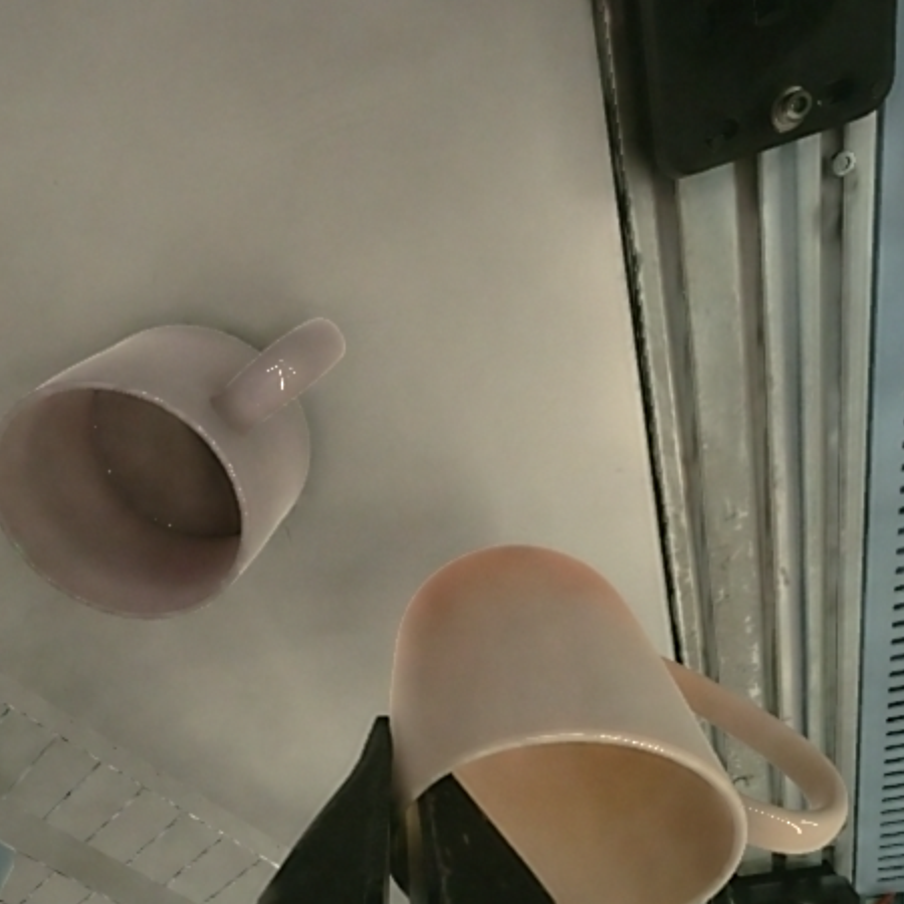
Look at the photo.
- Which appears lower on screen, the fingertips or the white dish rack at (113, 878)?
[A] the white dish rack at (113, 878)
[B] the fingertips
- A
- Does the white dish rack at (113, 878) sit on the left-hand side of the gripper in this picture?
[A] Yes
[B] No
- A
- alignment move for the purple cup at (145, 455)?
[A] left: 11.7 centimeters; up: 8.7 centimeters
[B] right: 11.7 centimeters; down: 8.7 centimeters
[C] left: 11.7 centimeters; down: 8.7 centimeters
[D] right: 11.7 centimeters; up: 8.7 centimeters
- A
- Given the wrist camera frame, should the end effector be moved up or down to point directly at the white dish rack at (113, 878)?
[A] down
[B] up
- A
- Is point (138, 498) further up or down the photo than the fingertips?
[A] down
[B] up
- B
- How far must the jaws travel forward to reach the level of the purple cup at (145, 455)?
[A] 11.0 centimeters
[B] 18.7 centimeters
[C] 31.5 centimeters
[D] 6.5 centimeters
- A
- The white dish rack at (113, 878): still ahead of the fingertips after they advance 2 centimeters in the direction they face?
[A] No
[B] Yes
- B
